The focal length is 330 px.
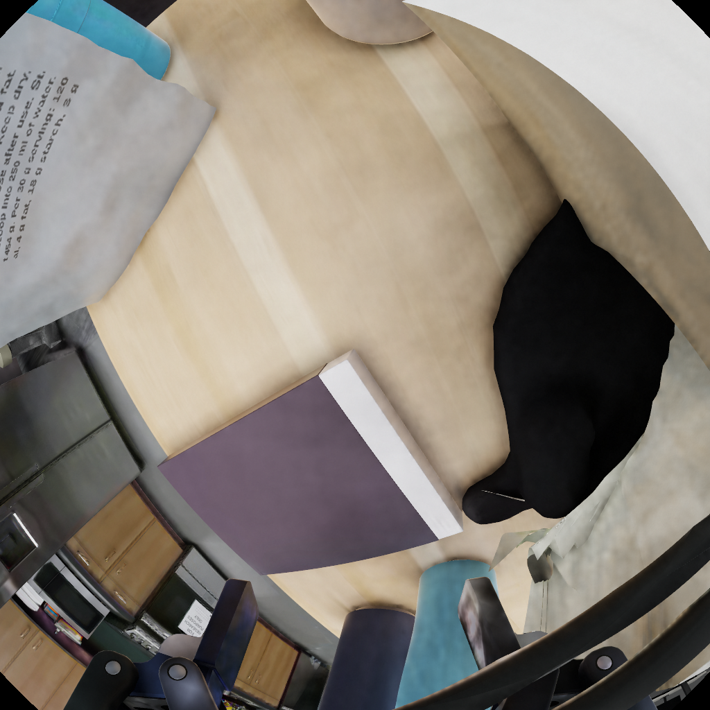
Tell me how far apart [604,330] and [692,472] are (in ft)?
0.293

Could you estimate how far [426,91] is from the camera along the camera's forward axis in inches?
5.29

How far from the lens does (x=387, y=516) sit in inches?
8.06

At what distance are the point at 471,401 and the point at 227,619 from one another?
0.549 feet

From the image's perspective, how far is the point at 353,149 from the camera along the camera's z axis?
15.4 centimetres

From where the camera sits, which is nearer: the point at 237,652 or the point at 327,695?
the point at 237,652

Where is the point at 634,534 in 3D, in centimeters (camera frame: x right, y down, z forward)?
(12.3, 8.0, 9.2)

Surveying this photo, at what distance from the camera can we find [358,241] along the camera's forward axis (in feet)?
0.560

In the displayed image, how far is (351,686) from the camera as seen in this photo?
0.616 feet

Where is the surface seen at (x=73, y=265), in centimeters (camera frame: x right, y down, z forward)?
(-17.9, -5.7, 14.9)

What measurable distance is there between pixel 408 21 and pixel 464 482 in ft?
0.914

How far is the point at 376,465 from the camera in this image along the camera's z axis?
191mm

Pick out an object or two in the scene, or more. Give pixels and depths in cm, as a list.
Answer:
- purple flat box [373,495]: 20.0 cm

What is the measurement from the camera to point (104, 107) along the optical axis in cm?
8.7

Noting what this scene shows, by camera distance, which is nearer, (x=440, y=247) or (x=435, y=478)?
(x=440, y=247)

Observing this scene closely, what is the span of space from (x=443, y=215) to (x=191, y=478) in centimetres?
26.4

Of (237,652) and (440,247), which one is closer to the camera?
(237,652)

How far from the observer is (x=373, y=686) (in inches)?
7.27
